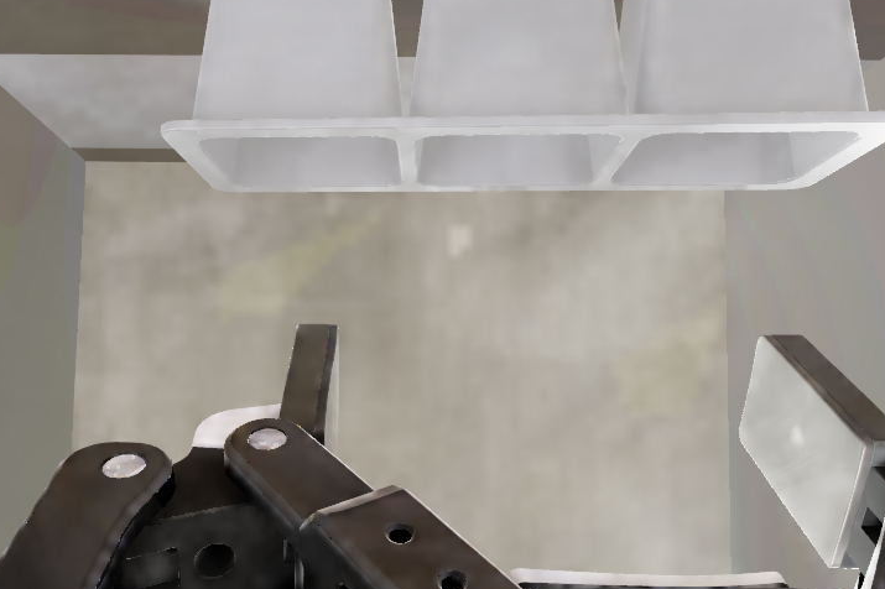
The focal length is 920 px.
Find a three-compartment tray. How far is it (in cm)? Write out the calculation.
Pixel: (727, 16)
Opposite edges: (203, 48), (852, 23)
Size in pixels = sqrt((852 - 203)^2 + (48 - 23)^2) = 649 px
Real size: about 12.1 cm
Depth = focal length * real size / size in pixels = 920 * 12.1 / 649 = 17.2 cm
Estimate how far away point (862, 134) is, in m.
0.168
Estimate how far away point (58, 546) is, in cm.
9.7
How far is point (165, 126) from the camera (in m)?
0.175
